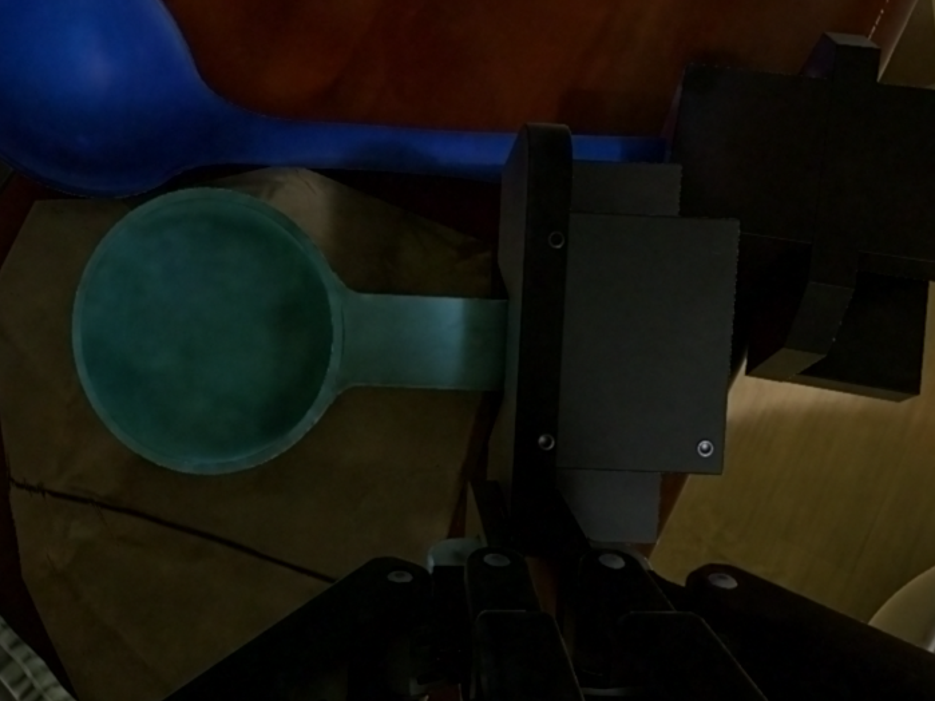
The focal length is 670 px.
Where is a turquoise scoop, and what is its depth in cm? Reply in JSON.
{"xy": [162, 304], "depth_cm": 19.4}
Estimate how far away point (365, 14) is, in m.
0.252
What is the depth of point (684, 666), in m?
0.089
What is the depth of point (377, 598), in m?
0.109
